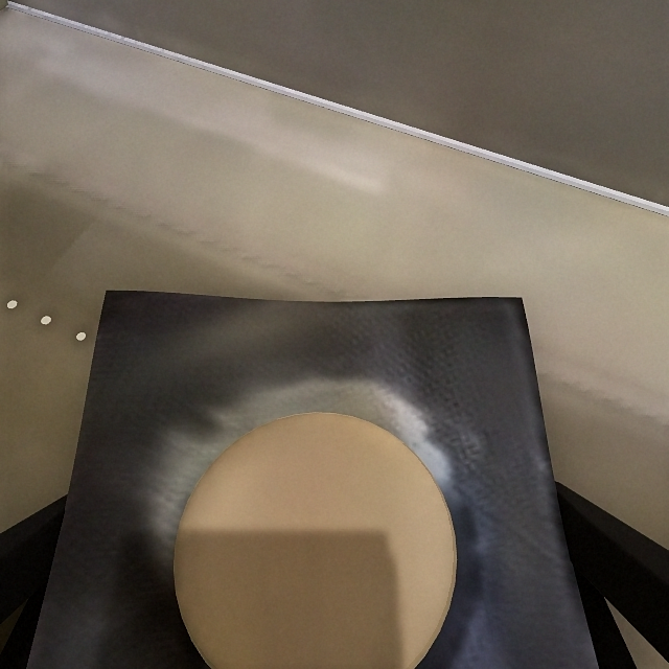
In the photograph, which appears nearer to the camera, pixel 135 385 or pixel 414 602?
pixel 414 602

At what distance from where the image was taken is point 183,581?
90 mm

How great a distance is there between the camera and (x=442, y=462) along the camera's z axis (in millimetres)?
108

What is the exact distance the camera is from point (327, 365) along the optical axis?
0.12 meters

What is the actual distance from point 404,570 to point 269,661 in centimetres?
2.5

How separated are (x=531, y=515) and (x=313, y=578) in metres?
0.04

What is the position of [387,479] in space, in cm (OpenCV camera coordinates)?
(0.9, 2.6, 9.9)

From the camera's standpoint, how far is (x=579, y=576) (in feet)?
0.32

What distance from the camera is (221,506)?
0.10 m

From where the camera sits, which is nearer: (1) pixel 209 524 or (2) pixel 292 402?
(1) pixel 209 524

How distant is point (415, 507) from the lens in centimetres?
9.6

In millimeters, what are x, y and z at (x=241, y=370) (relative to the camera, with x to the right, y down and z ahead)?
(-19, 8, 116)

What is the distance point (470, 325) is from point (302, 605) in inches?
2.44

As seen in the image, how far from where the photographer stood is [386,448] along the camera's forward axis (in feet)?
0.34

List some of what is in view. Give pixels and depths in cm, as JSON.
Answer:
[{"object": "beige soap bar", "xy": [268, 567], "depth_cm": 9.0}]

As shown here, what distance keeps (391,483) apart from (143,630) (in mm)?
48

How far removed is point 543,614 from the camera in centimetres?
9.0
